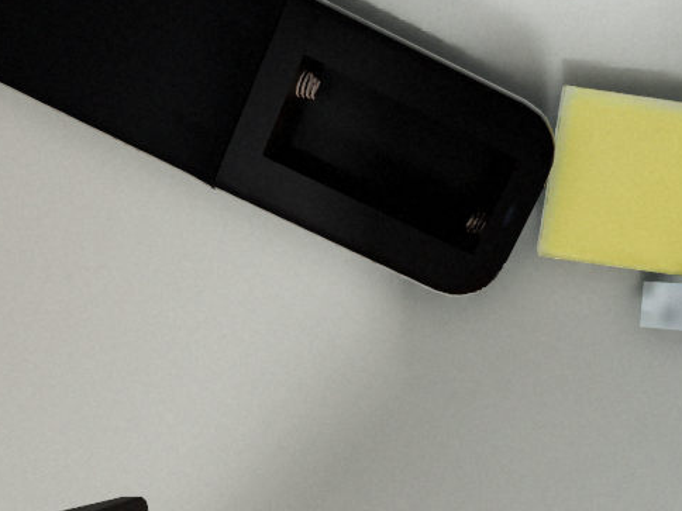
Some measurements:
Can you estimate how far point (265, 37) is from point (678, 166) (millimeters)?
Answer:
90
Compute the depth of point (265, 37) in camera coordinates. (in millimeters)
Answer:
149
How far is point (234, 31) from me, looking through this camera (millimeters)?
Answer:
152
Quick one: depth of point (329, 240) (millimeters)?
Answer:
156
